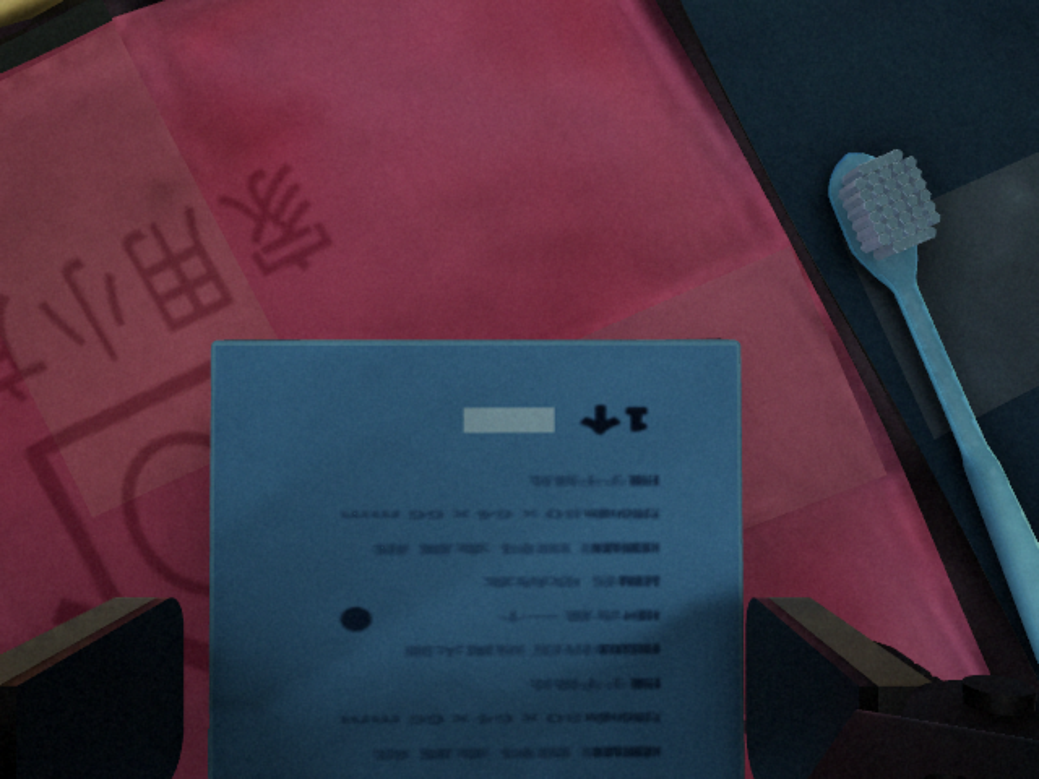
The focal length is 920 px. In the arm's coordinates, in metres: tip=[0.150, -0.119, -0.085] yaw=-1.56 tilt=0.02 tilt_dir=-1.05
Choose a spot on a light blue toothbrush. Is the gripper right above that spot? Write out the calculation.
Light blue toothbrush: at (880, 195)
Where the gripper would land: (466, 663)
Offset right in the image ~ 0.081 m
Offset up in the image ~ 0.075 m
Image right, in the arm's axes = (cos(yaw), sin(yaw)) = (cos(-1.56), sin(-1.56)) = (0.011, -1.000)
Image up, in the arm's axes = (-sin(yaw), cos(yaw)) = (1.000, 0.011)
Move = offset right * image right + offset up * image up = 0.081 * (0.011, -1.000) + 0.075 * (1.000, 0.011) = (0.076, -0.080) m
New position = tip + move = (0.150, -0.119) + (0.076, -0.080) = (0.226, -0.199) m
Distance to move = sqrt(0.076**2 + (-0.080)**2) = 0.110 m
Lined up (within 0.02 m)? 0.110 >= 0.02, so no
